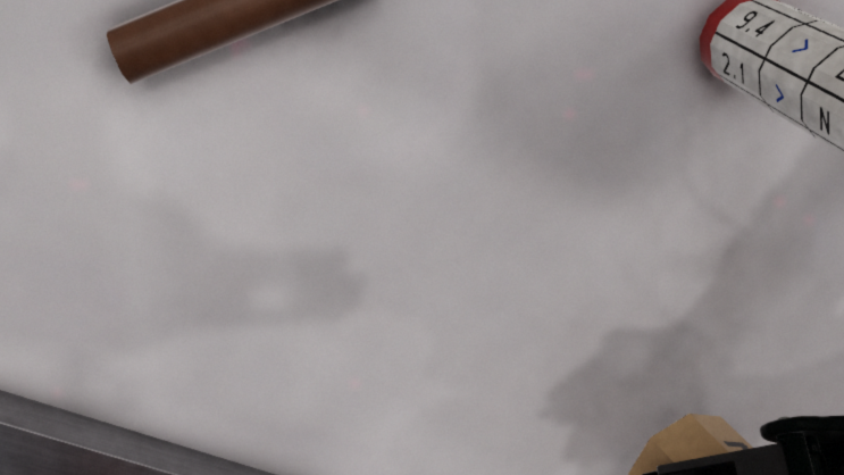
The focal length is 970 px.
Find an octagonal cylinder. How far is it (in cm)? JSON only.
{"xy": [834, 63], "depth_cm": 26.8}
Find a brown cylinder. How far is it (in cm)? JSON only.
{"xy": [244, 13], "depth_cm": 28.9}
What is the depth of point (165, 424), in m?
0.366
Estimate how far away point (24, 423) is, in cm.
33.9
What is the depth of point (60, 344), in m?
0.346
